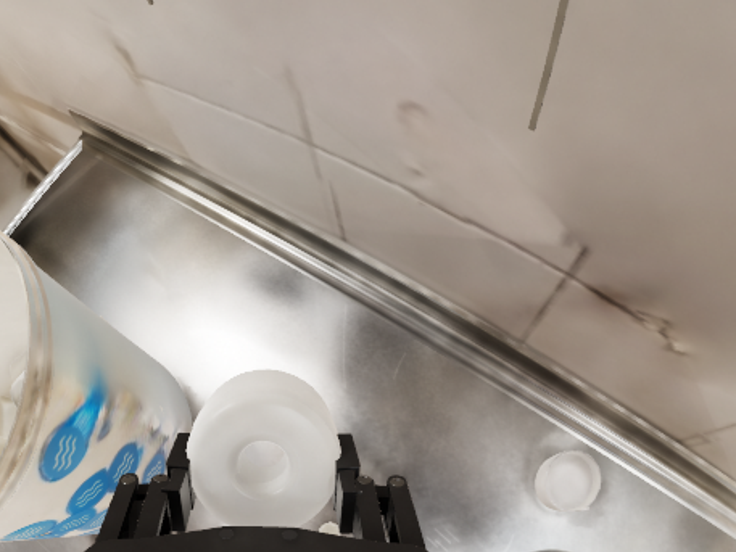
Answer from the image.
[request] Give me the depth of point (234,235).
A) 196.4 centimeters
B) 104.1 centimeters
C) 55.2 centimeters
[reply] C) 55.2 centimeters
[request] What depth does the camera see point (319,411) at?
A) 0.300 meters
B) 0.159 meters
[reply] B) 0.159 meters
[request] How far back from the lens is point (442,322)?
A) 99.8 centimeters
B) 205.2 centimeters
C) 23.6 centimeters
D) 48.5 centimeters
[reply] D) 48.5 centimeters
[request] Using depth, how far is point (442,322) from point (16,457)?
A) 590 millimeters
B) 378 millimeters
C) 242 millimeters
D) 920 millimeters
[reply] B) 378 millimeters
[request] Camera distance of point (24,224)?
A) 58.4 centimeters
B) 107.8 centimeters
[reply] A) 58.4 centimeters
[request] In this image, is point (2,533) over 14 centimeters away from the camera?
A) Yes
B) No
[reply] A) Yes
